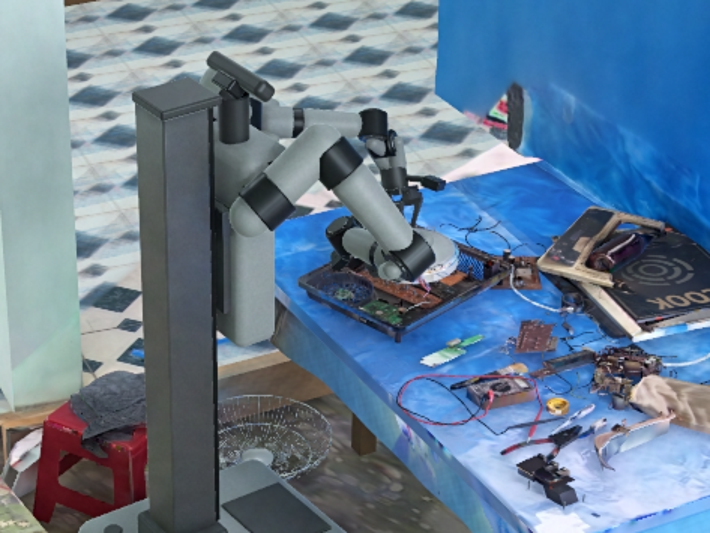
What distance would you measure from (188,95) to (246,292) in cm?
41.8

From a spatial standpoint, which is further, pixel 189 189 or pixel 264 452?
pixel 264 452

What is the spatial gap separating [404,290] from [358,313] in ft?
0.580

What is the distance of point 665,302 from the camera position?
4337 mm

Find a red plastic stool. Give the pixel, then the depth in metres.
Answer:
[129,488], 4.598 metres

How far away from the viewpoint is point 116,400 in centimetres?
467.2

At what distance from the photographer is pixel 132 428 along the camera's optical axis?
4610mm

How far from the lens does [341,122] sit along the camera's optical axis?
440.7 centimetres

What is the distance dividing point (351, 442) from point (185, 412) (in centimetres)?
100.2

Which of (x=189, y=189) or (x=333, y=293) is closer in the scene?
(x=189, y=189)

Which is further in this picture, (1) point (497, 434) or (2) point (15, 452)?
(2) point (15, 452)

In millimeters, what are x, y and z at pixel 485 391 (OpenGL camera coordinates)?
(251, -239, -4084)

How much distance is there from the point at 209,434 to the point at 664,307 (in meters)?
0.958

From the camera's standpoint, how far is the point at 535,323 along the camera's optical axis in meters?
4.347

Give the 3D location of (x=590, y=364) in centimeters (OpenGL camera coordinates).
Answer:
(46.7, -19.3, -422.2)

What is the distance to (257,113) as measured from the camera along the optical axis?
14.239 ft

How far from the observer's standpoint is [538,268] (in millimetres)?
4470

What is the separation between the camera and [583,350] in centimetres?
424.4
